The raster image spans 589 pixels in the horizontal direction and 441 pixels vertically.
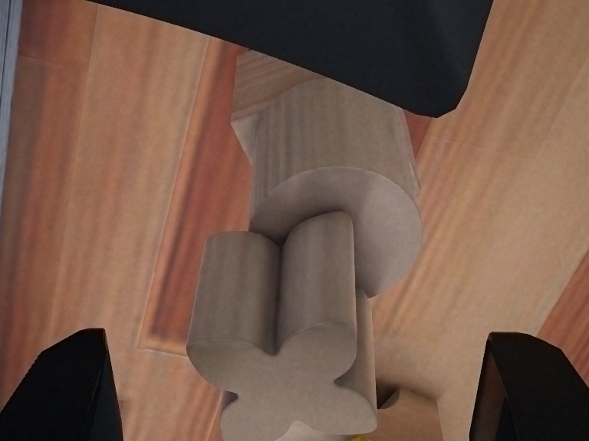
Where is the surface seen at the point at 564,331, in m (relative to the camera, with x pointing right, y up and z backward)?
(0.085, -0.035, -0.279)

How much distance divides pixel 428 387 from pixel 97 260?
0.117 m

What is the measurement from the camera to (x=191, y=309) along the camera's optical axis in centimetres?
27.2

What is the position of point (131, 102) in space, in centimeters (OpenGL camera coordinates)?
(-4.3, 3.1, -22.9)

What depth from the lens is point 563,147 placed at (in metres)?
0.239

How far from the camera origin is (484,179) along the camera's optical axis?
0.802ft

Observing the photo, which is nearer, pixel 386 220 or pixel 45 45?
pixel 386 220

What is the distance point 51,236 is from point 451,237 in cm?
11.6

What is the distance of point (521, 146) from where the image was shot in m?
0.238

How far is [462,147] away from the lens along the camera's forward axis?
0.782 feet

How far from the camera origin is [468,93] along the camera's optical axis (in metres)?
0.229

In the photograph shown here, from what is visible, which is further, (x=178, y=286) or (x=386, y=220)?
(x=178, y=286)

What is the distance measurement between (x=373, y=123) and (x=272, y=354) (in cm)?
4.7

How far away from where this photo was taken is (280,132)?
0.494 ft

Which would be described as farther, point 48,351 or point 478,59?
point 478,59

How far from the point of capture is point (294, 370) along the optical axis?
12.6cm
